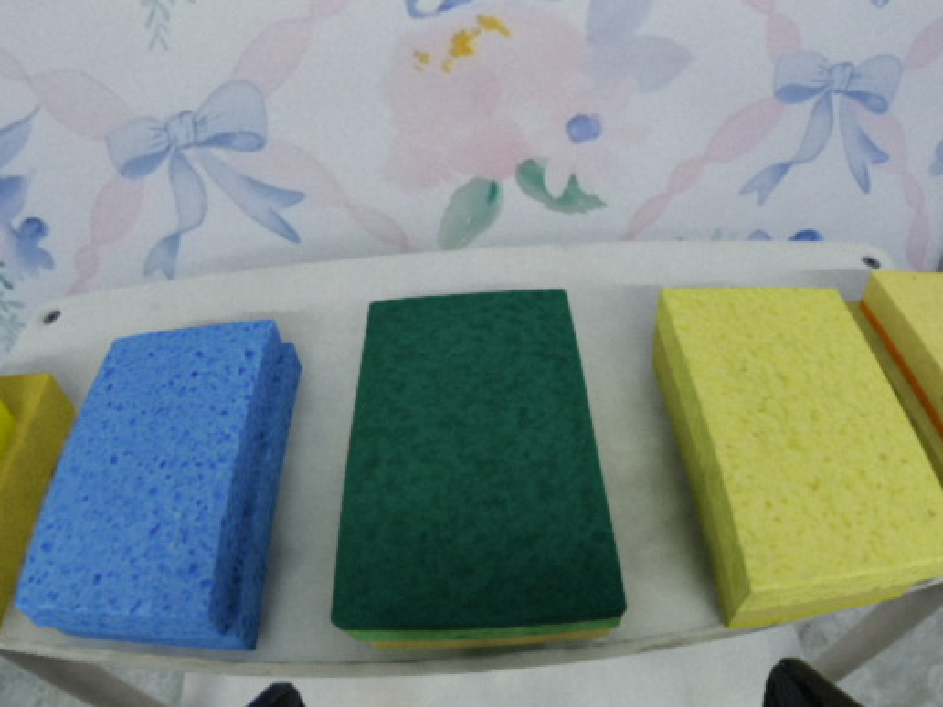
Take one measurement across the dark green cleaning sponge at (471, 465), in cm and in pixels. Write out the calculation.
Physical size: about 6.8 cm
Endpoints: (345, 473), (599, 457)
Size in pixels = sqrt((599 - 345)^2 + (473 - 457)^2) = 255 px
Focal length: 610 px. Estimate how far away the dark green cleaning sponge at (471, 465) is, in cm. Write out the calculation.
Depth = focal length * physical size / size in pixels = 610 * 6.8 / 255 = 16.3 cm
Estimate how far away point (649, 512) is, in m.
0.193
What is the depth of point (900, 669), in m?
0.458
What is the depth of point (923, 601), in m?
0.246
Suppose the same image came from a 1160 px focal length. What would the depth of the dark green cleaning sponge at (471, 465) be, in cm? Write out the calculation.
Depth = focal length * physical size / size in pixels = 1160 * 6.8 / 255 = 30.9 cm
